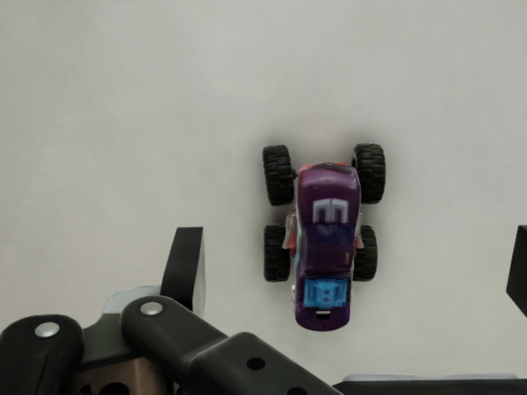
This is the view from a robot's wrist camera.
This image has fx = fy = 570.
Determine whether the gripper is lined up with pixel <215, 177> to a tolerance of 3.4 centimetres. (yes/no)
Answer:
no
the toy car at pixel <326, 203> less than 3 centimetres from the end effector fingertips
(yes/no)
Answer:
no
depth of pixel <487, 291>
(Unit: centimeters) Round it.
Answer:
The camera sees pixel <487, 291> at a depth of 30 centimetres.
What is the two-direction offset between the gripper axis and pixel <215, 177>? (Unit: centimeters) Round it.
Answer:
The in-plane displacement from the gripper axis to pixel <215, 177> amounts to 4 centimetres left and 2 centimetres down.
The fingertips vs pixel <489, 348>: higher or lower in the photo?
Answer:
The fingertips are higher in the photo.
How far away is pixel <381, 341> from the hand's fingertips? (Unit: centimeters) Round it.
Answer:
Right now, pixel <381, 341> is 16 centimetres from the gripper tips.
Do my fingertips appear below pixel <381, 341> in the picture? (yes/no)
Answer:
No.
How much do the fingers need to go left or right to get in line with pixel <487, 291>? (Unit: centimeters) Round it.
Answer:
The off-center distance of pixel <487, 291> from the gripper centerline is 10 centimetres right.
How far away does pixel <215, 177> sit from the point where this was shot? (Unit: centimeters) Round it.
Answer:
Pixel <215, 177> lies at roughly 27 centimetres from the camera.
